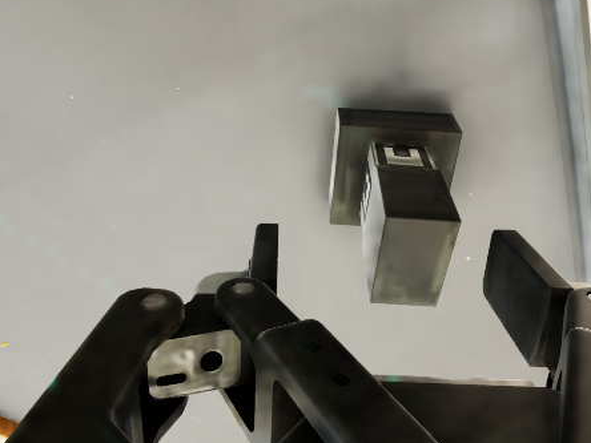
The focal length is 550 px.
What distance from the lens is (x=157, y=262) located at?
0.24 metres

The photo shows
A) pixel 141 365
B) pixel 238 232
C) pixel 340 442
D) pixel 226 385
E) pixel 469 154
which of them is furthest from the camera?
pixel 238 232

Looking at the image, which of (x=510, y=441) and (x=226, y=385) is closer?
(x=510, y=441)

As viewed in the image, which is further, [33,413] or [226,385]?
[226,385]

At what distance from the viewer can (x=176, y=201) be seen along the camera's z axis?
221mm

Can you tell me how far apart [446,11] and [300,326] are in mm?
124

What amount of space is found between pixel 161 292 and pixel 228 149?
10.0cm

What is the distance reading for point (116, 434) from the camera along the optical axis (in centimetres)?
8.0

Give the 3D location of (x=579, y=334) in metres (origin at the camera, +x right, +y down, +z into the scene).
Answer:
(0.051, 0.020, 0.101)

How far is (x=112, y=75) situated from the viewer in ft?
0.62

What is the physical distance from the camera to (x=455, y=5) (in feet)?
0.58

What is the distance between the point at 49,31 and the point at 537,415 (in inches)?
7.02

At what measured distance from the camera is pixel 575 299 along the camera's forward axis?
0.12 metres

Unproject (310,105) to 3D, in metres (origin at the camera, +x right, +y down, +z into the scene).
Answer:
(0.005, -0.041, 0.196)

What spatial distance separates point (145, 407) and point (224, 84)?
4.53 inches

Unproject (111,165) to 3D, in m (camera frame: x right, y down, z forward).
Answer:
(-0.071, -0.022, 0.212)

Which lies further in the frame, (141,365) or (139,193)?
(139,193)

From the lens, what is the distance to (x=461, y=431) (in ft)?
0.29

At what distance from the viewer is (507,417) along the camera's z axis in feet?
0.30

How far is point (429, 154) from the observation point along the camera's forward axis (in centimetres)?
18.4

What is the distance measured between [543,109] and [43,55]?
0.17m

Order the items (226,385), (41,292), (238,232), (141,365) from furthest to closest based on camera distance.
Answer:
1. (41,292)
2. (238,232)
3. (226,385)
4. (141,365)

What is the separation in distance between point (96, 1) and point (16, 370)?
20.1 centimetres
